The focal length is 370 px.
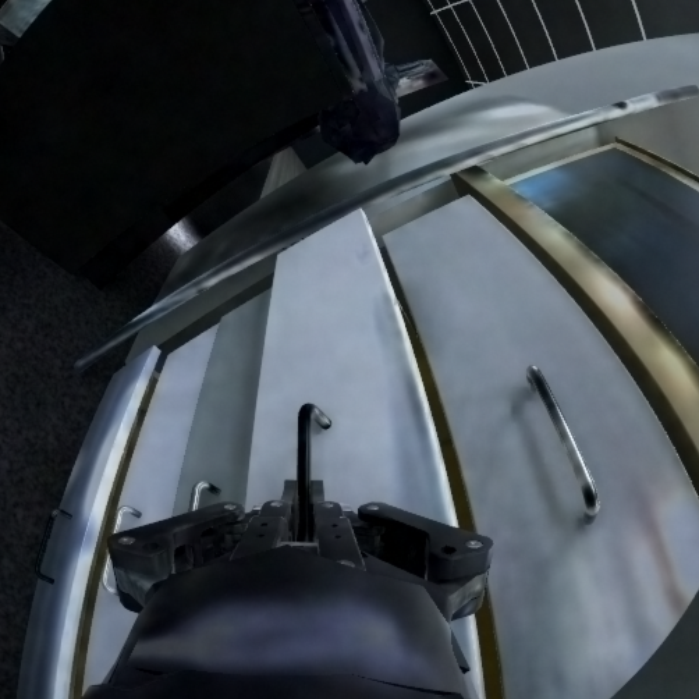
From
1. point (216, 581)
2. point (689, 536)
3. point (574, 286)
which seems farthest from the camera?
point (574, 286)

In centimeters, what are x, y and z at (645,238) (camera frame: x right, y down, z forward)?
(36.5, -13.7, 33.3)

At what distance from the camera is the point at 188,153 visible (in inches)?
18.41

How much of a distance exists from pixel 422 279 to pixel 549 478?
0.25m

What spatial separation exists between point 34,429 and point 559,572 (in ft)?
2.61

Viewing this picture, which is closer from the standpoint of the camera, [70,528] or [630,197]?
[70,528]

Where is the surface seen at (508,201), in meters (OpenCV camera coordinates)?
(0.198, -0.181, 0.396)

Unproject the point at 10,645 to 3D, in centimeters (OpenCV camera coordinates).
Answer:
(-52.0, 46.7, 24.9)

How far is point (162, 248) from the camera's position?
1139mm

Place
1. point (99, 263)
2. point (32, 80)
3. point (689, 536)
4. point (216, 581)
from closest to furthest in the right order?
point (216, 581), point (689, 536), point (32, 80), point (99, 263)

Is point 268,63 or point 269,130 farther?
point 269,130

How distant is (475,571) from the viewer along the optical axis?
9.6 centimetres

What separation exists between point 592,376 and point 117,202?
738 millimetres

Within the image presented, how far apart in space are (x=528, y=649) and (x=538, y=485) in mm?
101

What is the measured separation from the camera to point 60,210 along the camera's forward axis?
0.55m

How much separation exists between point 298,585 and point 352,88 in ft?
1.65

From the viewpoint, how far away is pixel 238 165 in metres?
0.65

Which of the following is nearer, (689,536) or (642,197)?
(689,536)

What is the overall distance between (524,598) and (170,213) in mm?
850

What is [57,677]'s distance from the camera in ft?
0.60

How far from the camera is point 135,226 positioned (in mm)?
701

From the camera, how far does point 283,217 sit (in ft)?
2.78

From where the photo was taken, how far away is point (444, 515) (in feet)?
0.55
